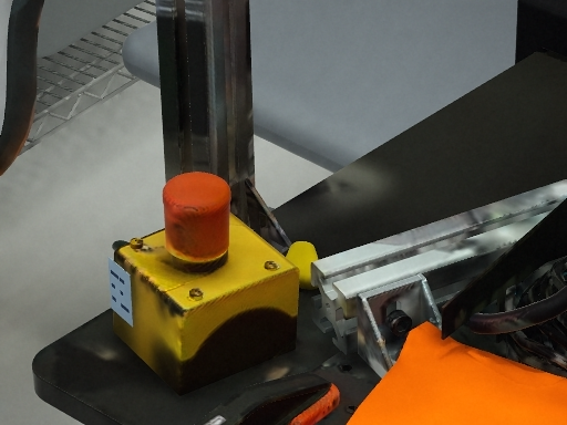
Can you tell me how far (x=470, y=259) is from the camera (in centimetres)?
124.8

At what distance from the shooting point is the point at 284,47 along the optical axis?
6.851ft

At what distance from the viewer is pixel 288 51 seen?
2081 millimetres

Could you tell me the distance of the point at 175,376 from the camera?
1229mm

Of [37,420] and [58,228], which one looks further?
[58,228]

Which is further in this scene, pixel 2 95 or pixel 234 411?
pixel 234 411

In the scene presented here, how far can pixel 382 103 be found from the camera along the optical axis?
78.68 inches

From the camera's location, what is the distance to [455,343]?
120.0cm

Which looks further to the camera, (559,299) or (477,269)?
(477,269)

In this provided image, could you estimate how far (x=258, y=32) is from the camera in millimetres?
2112

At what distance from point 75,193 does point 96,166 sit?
2.47 inches

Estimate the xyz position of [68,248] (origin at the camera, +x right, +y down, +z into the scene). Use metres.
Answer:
(-0.247, 0.041, 2.636)

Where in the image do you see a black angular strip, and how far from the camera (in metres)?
[532, 255], 1.240 metres

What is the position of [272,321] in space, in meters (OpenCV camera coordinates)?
(-0.006, 0.059, 1.244)

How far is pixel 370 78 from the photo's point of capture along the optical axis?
2.04 meters

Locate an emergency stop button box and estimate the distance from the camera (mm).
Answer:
(228, 312), 1222 mm

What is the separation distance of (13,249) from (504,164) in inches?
50.94

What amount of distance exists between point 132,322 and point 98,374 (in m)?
0.03

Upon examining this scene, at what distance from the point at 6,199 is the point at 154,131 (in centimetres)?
22.7
